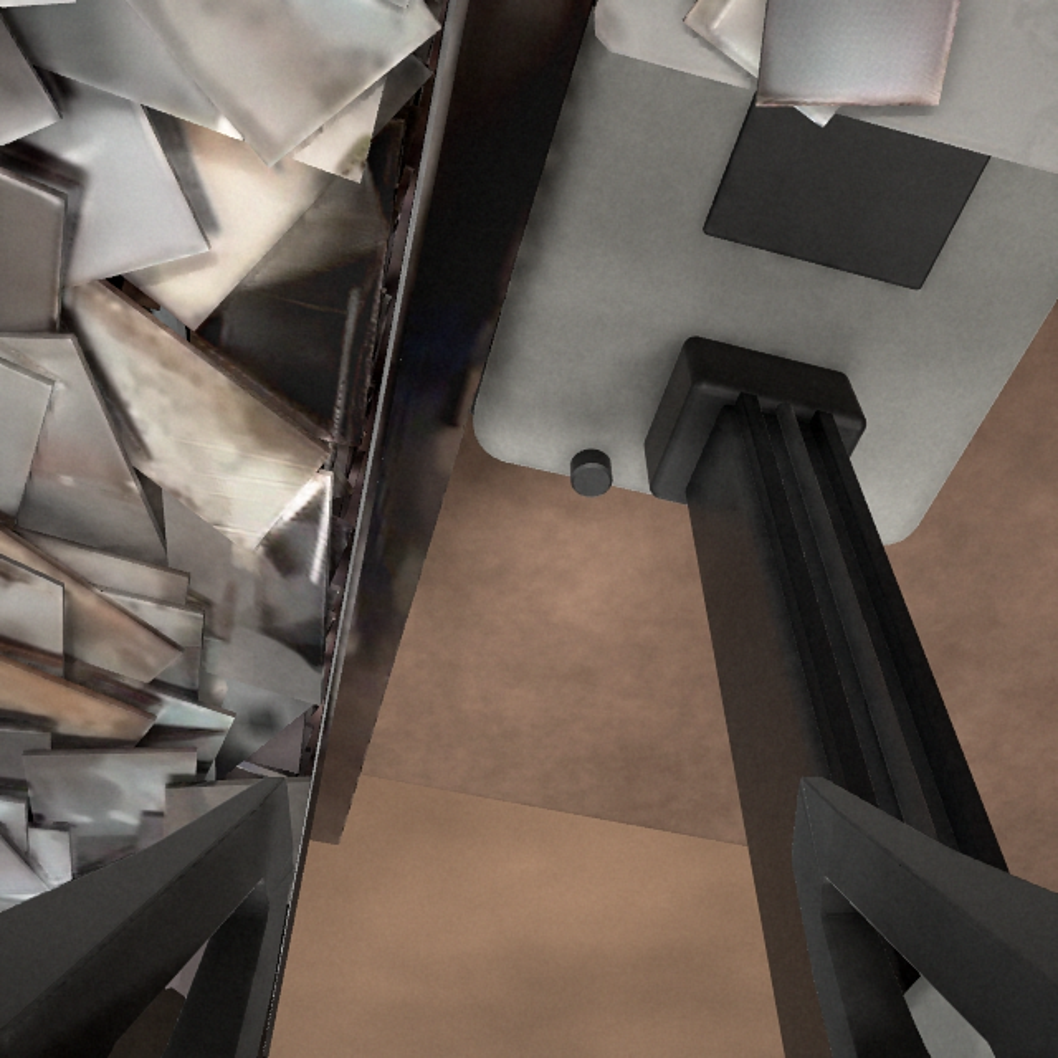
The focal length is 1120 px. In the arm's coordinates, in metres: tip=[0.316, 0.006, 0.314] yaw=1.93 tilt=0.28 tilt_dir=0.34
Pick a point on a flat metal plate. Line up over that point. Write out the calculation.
Flat metal plate: at (281, 619)
Going straight down, the gripper lands at: (539, 82)
Gap right in the image ≈ -0.099 m
Gap up in the image ≈ -0.170 m
Image right, in the arm's axes = (cos(yaw), sin(yaw)) = (cos(1.93), sin(1.93)) = (-0.352, 0.936)
Image up, in the arm's axes = (-sin(yaw), cos(yaw)) = (-0.936, -0.352)
Move = gap right × image right + gap up × image up = -0.099 × (-0.352, 0.936) + (-0.170) × (-0.936, -0.352) = (0.194, -0.033) m
Target = tip + move = (0.316, 0.006) + (0.194, -0.033) = (0.510, -0.027) m
Distance to move = √(0.194² + (-0.033)²) = 0.197 m
Lined up before moving (within 0.02 m)? 0.197 ≥ 0.02, so no
